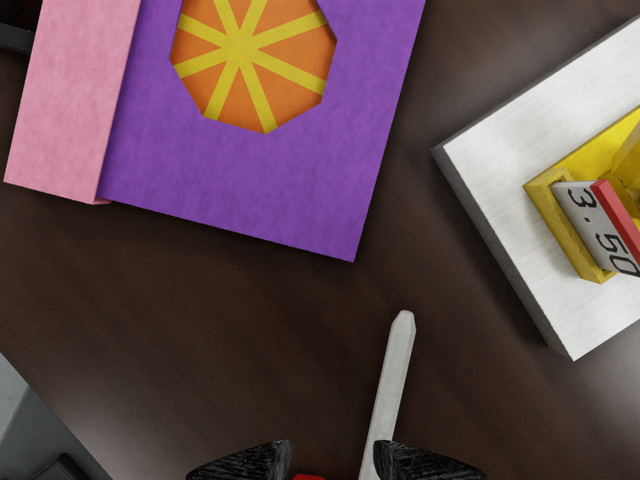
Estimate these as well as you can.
**What distance separates the plinth near (544, 107) from the camera? In centimeters, please.**
About 21.4 cm

**What distance separates the point at (159, 229) from the camera? In centimeters, please.**
About 23.1 cm

**What distance separates the point at (186, 357) from the camera? In centimeters, please.**
About 23.7 cm

**What distance separates the price tag near (602, 240) from the camera? In centimeters, please.**
About 19.2 cm

**What distance separates the stick near (400, 342) from the camera? In centimeters, please.**
About 21.9 cm

